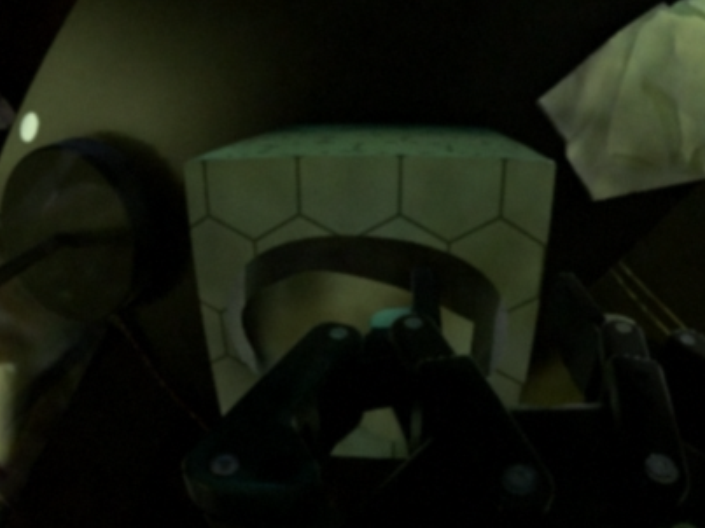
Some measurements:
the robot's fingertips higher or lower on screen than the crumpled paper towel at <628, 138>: lower
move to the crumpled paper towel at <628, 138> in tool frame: 9 cm to the right; 5 cm up; 10 cm forward
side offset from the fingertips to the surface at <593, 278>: 9 cm to the right
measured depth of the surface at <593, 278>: 28 cm
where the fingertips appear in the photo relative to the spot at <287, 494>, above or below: above
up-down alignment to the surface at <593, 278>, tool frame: 4 cm down
